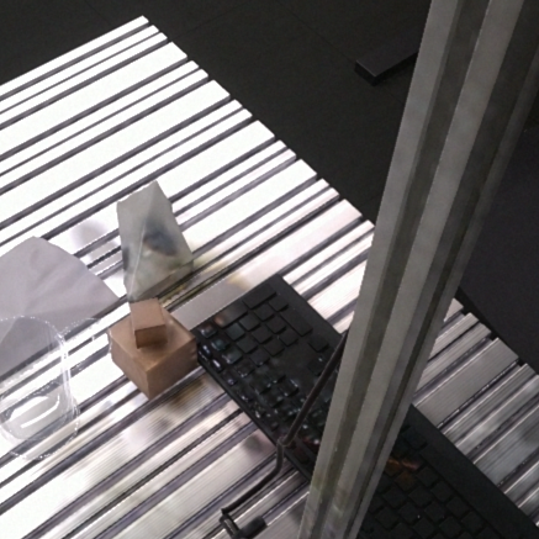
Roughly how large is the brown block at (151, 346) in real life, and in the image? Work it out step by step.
True span: about 8.5 cm
Edges: (124, 319), (182, 378)
Span in pixels = sqrt((182 - 124)^2 + (378 - 319)^2) = 83 px
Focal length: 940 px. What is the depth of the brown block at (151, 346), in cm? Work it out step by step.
Distance = focal length * true span / span in pixels = 940 * 8.5 / 83 = 96.3 cm
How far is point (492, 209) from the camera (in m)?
1.455
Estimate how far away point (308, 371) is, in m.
0.949
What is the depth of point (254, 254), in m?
1.058
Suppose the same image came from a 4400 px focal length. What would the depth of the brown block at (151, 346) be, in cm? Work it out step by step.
Distance = focal length * true span / span in pixels = 4400 * 8.5 / 83 = 450.6 cm
